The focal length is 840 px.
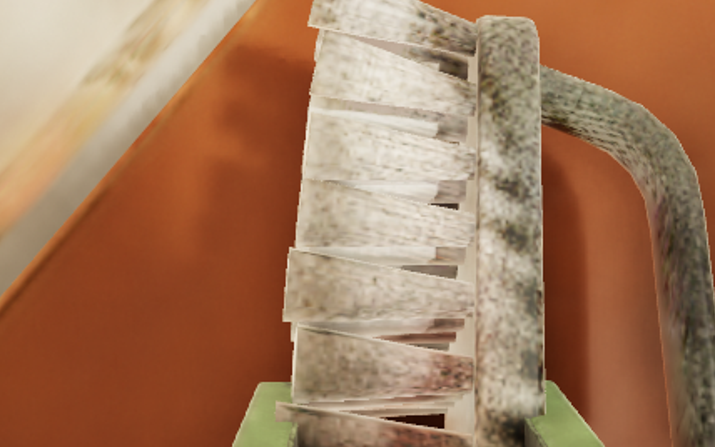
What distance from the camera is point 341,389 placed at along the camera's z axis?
0.103 metres

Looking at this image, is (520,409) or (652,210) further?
(652,210)

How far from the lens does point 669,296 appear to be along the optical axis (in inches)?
4.90

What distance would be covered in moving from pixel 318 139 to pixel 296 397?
0.107 ft

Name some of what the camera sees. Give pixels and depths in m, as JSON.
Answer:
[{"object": "scrub brush", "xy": [455, 306], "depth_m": 0.108}]

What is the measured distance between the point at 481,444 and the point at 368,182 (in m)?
0.040

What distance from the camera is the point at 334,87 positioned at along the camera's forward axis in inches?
4.49

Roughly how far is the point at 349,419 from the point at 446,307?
0.019m

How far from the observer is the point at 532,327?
10.6 centimetres

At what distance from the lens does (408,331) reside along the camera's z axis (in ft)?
0.387

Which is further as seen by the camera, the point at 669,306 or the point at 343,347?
the point at 669,306

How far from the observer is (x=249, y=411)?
0.345 ft

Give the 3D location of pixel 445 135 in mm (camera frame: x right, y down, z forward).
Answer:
(13, -13, 127)

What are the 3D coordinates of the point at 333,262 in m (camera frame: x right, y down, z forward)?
(-0.003, 0.005, 0.107)

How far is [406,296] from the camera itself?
107 mm

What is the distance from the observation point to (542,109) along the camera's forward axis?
133 millimetres

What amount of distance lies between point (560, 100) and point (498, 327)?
4.2 cm

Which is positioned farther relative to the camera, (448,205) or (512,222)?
(448,205)
